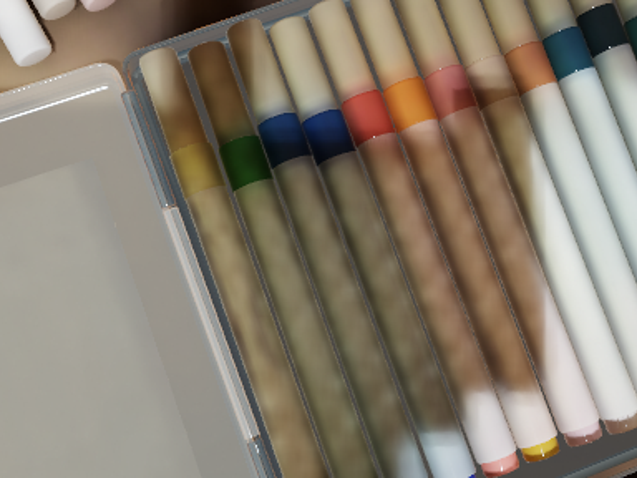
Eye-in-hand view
Please tell me the depth of the white marker near column 443, row 339 as seen from the camera. I need it in mm.
Answer: about 238 mm
Please tell me the depth of the point at column 93, row 39 as seen from the camera. I need it in mm.
Answer: about 255 mm
Please tell me the depth of the point at column 365, row 163 as seen from the camera. I need it in mm.
Answer: about 246 mm
Please tell me the depth of the point at column 203, row 226 as seen from the camera. I need it in mm.
Answer: about 239 mm
Please tell me the depth of the point at column 525, row 175 as seen from the camera. I need it in mm.
Answer: about 245 mm
Please tell me the depth of the point at column 573, row 319 as seen from the camera. I need it in mm.
Answer: about 242 mm
Give the depth of the point at column 374, row 228 relative to the camera. I need it in mm.
Answer: about 240 mm
